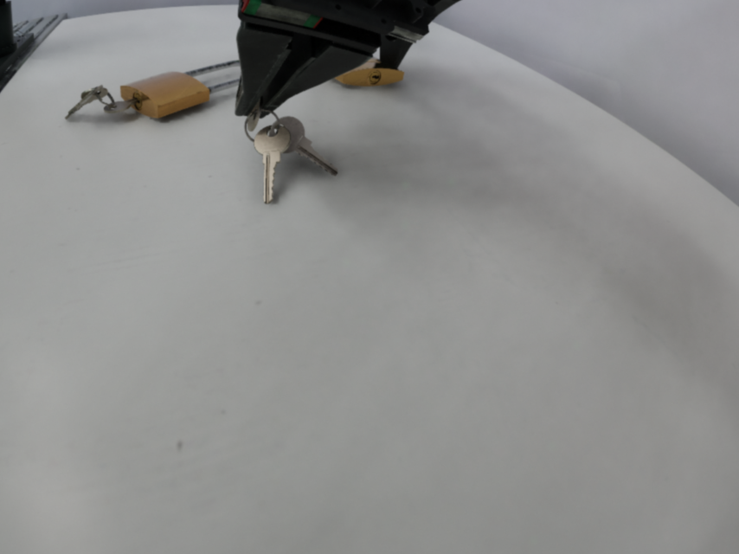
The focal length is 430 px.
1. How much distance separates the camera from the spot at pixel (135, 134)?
0.23 metres
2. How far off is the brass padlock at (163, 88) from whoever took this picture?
0.25 metres
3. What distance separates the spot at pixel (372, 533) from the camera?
0.10 metres
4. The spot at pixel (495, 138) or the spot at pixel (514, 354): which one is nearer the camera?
the spot at pixel (514, 354)
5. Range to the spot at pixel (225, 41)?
0.41 metres
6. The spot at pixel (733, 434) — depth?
0.14 metres
